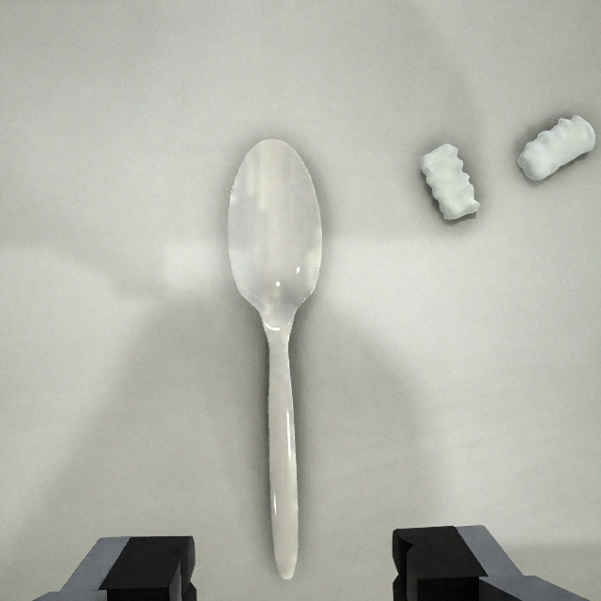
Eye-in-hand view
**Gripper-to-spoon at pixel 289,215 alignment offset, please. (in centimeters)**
It needs 0.1 cm left and 7.1 cm up.

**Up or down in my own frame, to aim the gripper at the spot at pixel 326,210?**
Move the gripper up.

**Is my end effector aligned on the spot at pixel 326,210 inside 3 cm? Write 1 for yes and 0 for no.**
0

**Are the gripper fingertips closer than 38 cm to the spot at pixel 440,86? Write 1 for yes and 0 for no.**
1

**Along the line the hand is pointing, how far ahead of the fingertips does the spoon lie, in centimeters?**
8.8 cm from the fingertips.

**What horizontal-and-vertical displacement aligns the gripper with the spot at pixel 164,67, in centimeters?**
Shift it 4.3 cm left and 12.1 cm up.

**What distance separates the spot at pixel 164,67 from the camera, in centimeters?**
That's 17.4 cm.

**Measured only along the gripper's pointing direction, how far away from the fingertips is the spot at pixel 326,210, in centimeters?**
9.1 cm from the fingertips.

